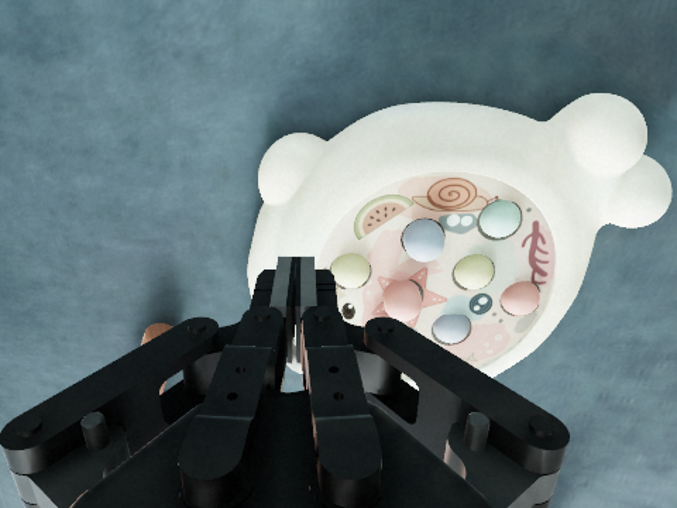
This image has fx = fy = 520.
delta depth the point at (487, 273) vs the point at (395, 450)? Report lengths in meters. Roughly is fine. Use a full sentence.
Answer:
The difference in camera distance, the point at (487, 273) minus the point at (395, 450), is 0.19 m.
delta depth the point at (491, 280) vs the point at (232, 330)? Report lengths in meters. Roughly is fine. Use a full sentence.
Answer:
The difference in camera distance, the point at (491, 280) minus the point at (232, 330), is 0.16 m.
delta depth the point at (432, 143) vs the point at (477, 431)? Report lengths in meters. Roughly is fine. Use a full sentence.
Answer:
The difference in camera distance, the point at (432, 143) minus the point at (477, 431), is 0.16 m.
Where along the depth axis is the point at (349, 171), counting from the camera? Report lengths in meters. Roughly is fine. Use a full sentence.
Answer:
The picture puts the point at (349, 171) at a depth of 0.28 m.
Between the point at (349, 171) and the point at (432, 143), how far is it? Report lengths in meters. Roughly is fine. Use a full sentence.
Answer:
Taking depth into account, the point at (432, 143) and the point at (349, 171) are 0.05 m apart.
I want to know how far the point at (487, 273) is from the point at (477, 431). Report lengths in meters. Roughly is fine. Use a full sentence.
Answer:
The 3D distance between the point at (487, 273) and the point at (477, 431) comes to 0.19 m.
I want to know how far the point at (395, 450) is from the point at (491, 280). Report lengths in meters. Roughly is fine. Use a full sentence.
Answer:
Measured point to point, the point at (395, 450) and the point at (491, 280) are 0.22 m apart.
